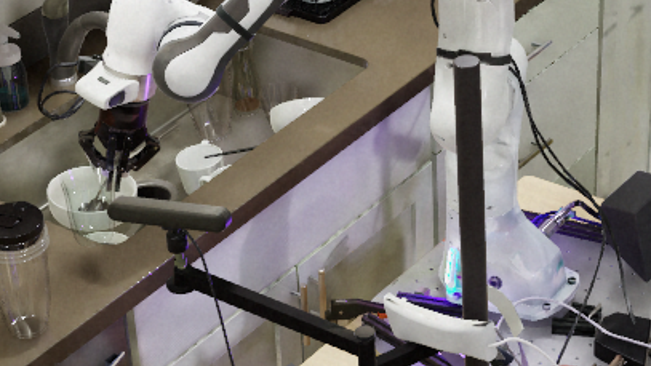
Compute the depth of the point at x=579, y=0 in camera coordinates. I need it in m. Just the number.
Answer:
4.1
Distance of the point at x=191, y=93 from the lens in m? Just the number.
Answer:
2.9
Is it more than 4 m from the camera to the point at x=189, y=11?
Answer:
nope
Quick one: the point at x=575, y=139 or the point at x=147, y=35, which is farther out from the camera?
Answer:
point at x=575, y=139
